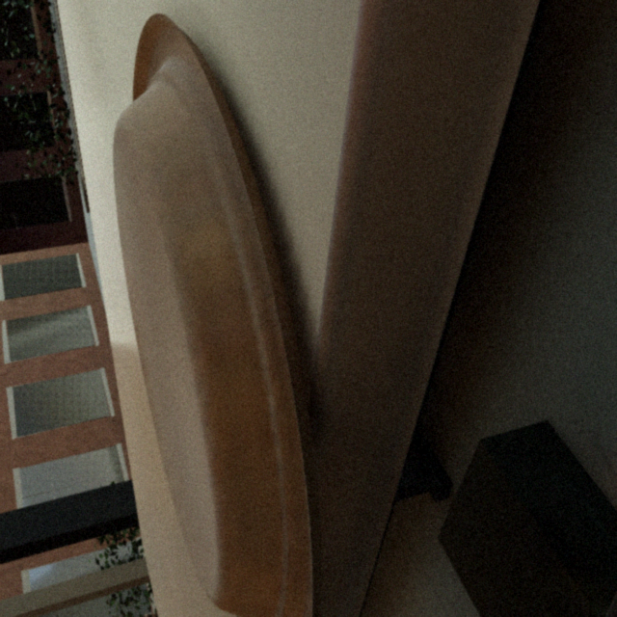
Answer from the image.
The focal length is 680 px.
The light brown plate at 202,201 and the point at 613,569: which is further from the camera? the point at 613,569
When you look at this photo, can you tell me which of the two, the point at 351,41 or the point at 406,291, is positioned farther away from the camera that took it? The point at 406,291, it's more distant.
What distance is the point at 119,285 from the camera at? It's roughly 0.700 meters from the lens.
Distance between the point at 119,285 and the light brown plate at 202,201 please I'd say 0.555 meters.
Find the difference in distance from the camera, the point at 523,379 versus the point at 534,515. 0.203 meters more distance.
